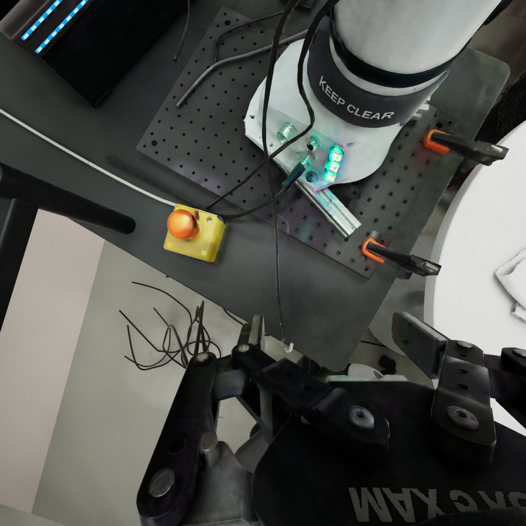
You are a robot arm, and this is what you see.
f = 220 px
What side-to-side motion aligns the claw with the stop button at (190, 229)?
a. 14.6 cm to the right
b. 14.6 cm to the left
b
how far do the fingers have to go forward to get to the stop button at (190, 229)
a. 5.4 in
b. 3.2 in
a
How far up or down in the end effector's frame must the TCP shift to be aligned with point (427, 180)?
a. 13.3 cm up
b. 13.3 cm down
a
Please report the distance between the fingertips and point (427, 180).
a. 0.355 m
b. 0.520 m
a
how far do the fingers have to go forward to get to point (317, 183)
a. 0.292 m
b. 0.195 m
b
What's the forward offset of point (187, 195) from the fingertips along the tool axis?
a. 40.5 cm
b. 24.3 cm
b
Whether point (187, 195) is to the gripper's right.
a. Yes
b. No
b
